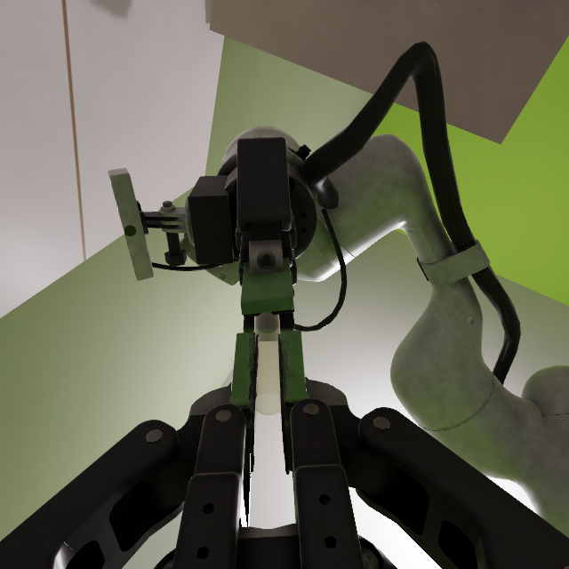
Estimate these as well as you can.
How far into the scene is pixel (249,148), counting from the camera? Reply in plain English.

Looking through the camera, pixel (249,148) is about 22.5 cm away.

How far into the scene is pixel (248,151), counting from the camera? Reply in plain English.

Looking through the camera, pixel (248,151) is about 22.4 cm away.

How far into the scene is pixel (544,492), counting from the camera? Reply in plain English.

Looking through the camera, pixel (544,492) is about 41.9 cm away.

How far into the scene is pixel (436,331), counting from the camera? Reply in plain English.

Looking through the camera, pixel (436,331) is about 45.2 cm away.

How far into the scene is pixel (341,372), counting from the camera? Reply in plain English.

Looking through the camera, pixel (341,372) is about 197.9 cm away.

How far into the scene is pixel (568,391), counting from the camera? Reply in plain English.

Looking through the camera, pixel (568,391) is about 48.5 cm away.

